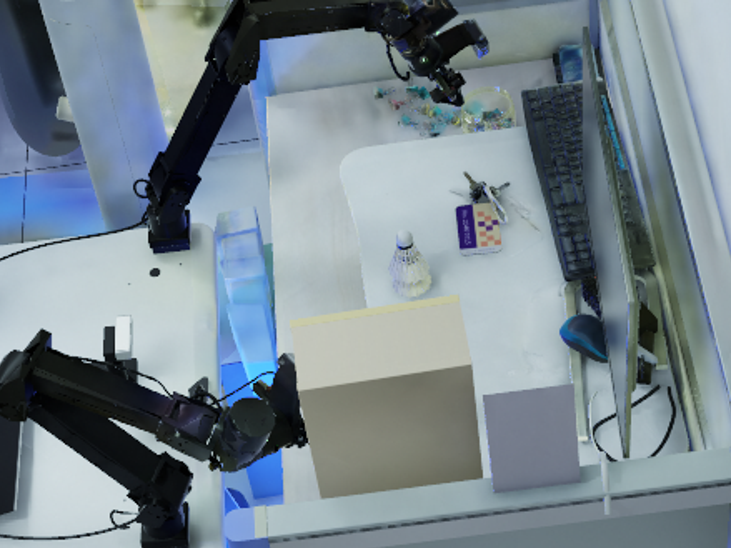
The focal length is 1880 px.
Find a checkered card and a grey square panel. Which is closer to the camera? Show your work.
Checkered card: pixel (478, 224), depth ≈ 297.8 cm
Grey square panel: pixel (542, 443), depth ≈ 212.7 cm
Compare the depths: 212.7 < 297.8
Answer: grey square panel
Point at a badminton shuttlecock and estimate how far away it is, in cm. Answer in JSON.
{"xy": [402, 272], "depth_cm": 286.6}
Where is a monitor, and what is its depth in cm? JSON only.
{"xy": [620, 274], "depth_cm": 238.8}
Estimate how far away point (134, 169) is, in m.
3.30
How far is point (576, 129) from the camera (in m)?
3.07
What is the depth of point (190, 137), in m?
2.94
